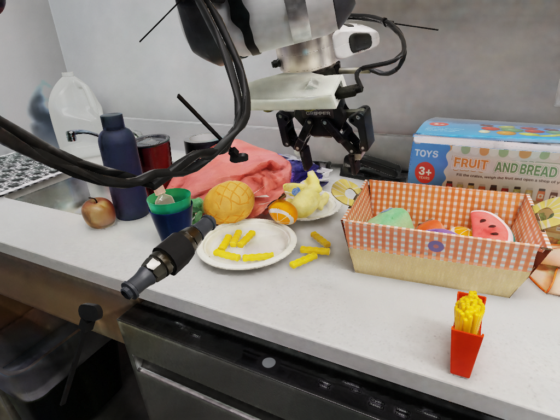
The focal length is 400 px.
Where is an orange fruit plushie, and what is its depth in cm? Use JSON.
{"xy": [276, 208], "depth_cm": 74.5}
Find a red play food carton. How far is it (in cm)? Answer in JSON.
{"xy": [468, 355], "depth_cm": 43.1}
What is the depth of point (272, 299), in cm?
59.7
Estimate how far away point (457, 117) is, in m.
0.923
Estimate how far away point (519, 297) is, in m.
0.570
